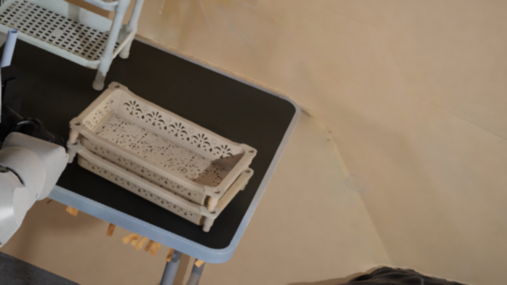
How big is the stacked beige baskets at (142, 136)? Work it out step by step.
Physical span ≈ 31.8 cm
Endpoints: (85, 108), (234, 181)
Span in pixels = sqrt((234 - 85)^2 + (181 - 108)^2) = 166 px
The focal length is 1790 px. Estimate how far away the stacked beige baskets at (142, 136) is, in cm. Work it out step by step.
Depth = focal length * physical span / span in pixels = 1790 * 31.8 / 166 = 342.9 cm
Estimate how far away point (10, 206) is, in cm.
261.9
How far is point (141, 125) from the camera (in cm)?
349.7
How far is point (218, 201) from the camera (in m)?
3.440
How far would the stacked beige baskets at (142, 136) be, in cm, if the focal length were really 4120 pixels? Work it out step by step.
Depth = focal length * physical span / span in pixels = 4120 * 31.8 / 166 = 789.3 cm
